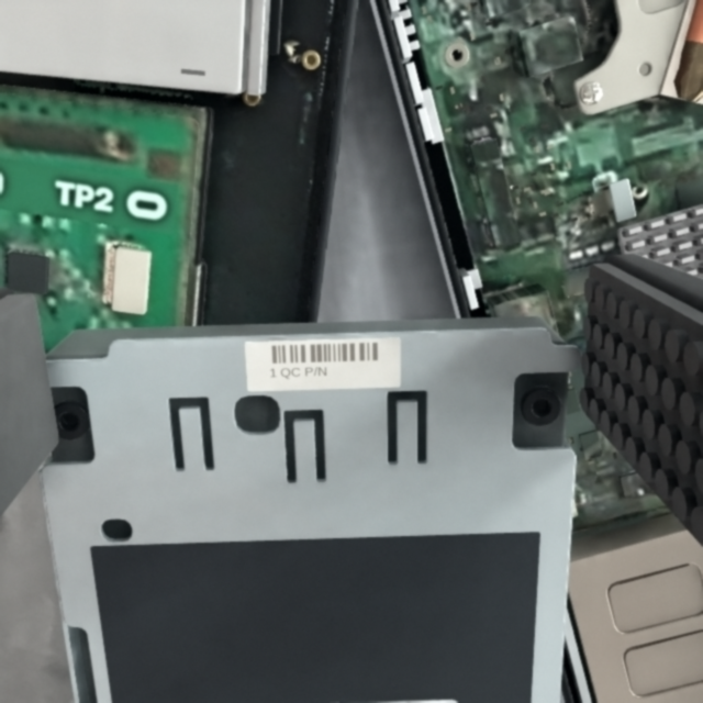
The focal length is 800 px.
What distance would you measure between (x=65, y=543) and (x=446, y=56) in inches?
5.60

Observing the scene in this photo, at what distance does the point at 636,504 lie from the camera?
221 mm

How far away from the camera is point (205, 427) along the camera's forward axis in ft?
0.356

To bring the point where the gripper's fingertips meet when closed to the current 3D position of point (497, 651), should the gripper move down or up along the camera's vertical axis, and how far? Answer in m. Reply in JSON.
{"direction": "down", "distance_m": 0.046}

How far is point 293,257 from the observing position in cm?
15.9

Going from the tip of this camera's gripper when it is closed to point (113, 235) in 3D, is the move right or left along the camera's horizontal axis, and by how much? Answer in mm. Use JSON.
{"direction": "left", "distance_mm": 40}

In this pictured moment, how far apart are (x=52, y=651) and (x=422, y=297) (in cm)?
12.6

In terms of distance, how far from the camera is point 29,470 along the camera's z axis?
93mm

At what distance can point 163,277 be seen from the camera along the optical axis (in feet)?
0.504

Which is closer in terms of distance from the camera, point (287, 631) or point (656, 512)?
point (287, 631)

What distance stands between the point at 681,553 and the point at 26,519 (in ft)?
0.540

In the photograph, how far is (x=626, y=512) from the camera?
0.222 meters

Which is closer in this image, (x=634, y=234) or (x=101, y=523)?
(x=101, y=523)

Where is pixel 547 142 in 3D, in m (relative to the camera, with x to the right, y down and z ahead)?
(0.049, -0.052, 0.198)

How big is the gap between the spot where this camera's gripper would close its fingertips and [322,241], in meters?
0.047

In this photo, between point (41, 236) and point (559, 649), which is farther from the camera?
point (41, 236)

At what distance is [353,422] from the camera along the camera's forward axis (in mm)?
105

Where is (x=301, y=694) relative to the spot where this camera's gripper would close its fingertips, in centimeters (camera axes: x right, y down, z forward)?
(-0.2, 5.3, 0.6)

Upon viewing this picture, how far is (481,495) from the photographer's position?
10.9cm

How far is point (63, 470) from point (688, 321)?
0.261 ft

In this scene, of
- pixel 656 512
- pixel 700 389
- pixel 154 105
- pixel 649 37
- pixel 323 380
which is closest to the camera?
pixel 700 389

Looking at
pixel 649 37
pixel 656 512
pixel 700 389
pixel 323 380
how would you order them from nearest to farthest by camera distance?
pixel 700 389 → pixel 323 380 → pixel 649 37 → pixel 656 512

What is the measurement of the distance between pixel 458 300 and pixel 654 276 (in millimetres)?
106

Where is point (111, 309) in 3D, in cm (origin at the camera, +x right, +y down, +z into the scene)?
(-4.7, -0.8, 15.5)

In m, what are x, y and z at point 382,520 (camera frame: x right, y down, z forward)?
(0.004, 0.023, 0.110)

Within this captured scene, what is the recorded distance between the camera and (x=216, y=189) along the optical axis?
0.155 meters
